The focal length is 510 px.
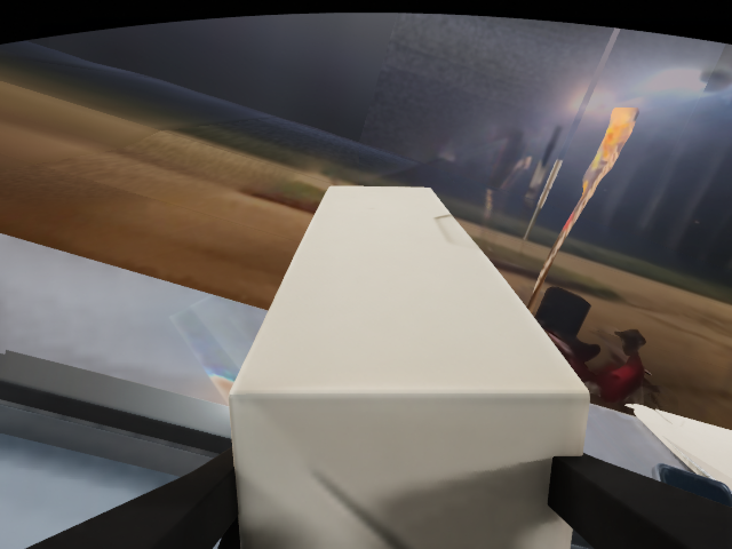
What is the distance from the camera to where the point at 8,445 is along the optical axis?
0.417m

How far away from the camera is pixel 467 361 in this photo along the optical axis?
9.7 centimetres

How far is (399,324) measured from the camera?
0.371ft

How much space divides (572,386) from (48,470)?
17.67 inches

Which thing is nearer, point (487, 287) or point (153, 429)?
point (487, 287)

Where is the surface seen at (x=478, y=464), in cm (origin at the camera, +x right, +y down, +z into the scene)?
(2.0, 3.4, 9.0)

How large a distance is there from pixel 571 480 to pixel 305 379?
47mm

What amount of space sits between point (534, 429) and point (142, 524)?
62 millimetres

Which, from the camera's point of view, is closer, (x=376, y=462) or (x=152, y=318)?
(x=376, y=462)

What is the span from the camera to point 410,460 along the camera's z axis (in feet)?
0.297

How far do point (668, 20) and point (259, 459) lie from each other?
0.090 m

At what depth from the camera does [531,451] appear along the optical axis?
8.9 centimetres

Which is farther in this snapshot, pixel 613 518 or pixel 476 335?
pixel 476 335

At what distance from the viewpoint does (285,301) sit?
0.416ft

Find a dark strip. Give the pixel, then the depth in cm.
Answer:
(207, 420), 45.0 cm

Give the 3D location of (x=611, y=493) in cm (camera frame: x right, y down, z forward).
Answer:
(3.4, 3.0, 7.1)

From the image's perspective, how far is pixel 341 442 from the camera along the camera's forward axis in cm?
9.0

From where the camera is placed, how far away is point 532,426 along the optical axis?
8.8 centimetres
